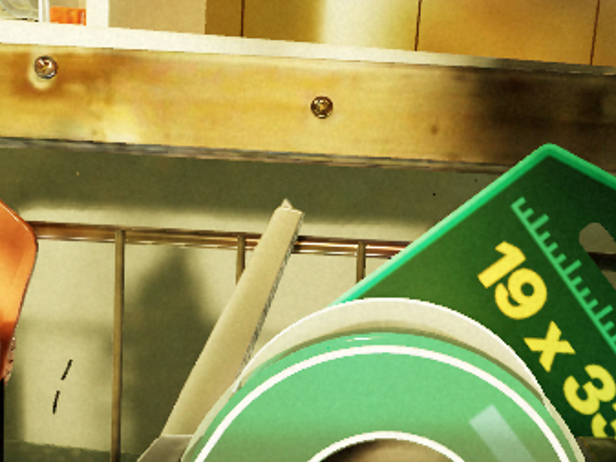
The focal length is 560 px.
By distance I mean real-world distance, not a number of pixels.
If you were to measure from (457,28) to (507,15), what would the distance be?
0.10m

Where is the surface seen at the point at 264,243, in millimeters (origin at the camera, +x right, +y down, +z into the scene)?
(-8, 3, 118)

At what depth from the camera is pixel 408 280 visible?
0.322 feet

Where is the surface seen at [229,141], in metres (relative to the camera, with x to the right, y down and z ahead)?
(-0.025, -0.030, 0.193)

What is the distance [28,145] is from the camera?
0.689 ft

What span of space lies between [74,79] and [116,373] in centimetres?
11.3

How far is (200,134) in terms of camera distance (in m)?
0.19

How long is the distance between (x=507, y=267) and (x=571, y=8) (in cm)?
117.5

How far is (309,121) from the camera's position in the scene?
18.7 cm

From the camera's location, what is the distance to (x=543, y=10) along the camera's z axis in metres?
1.07

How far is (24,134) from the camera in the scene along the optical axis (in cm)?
20.5

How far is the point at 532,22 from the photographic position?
1075mm

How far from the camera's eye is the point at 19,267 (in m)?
0.13

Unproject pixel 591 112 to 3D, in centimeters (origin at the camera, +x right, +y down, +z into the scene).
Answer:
(9.2, -3.9, 17.0)

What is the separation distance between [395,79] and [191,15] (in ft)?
1.02

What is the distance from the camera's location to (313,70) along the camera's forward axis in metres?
0.19
